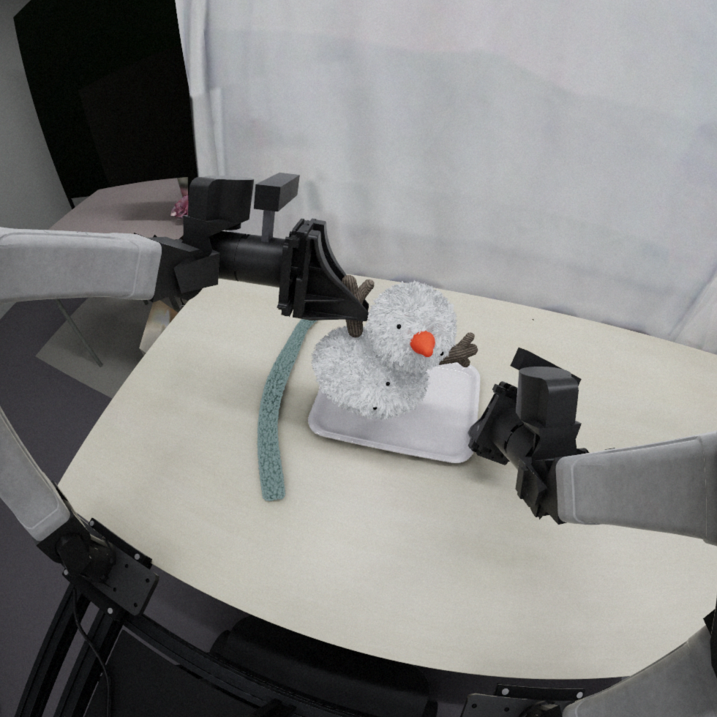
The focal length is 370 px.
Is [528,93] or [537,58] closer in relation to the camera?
[537,58]

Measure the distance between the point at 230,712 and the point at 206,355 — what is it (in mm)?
618

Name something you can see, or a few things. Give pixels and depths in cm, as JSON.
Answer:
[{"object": "plush snowman", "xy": [418, 314], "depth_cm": 38.3}, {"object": "teal scarf", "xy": [278, 382], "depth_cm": 62.0}]

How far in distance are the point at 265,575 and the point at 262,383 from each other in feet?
1.084

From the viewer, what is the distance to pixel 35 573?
0.935 m

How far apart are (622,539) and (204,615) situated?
119.2 centimetres

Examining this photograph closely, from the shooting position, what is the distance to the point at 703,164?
0.404m

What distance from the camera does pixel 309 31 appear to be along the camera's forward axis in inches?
19.05

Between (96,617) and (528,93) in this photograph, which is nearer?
(96,617)

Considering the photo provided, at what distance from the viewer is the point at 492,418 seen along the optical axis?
0.444 metres

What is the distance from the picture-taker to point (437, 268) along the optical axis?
2.609ft

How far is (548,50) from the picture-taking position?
393 mm

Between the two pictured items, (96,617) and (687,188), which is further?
(687,188)

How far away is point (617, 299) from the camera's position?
0.697m

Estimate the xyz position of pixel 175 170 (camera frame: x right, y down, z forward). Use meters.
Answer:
(-0.515, -0.527, 0.868)

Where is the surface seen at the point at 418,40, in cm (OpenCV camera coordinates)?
(10.1, -53.0, 45.5)

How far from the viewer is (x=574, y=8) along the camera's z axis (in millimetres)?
318

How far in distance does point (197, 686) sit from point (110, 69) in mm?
2168
